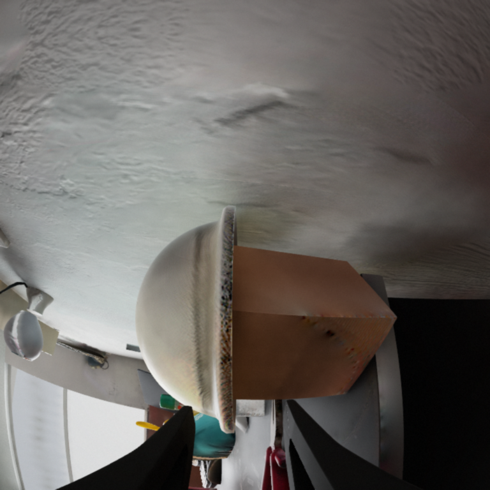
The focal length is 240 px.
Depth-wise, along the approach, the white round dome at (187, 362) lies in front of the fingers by 1.8 cm.
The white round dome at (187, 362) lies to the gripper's left.
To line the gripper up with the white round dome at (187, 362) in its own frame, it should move 2.2 cm to the left and 1.2 cm up.
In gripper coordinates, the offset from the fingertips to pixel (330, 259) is 6.1 cm to the right, 3.9 cm up and 9.3 cm forward.
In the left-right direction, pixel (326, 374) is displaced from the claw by 4.8 cm to the right.
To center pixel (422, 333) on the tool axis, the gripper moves 13.8 cm to the right and 1.5 cm down.
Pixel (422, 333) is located 15.4 cm from the end effector's fingertips.
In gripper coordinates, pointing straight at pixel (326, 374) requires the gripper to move down.
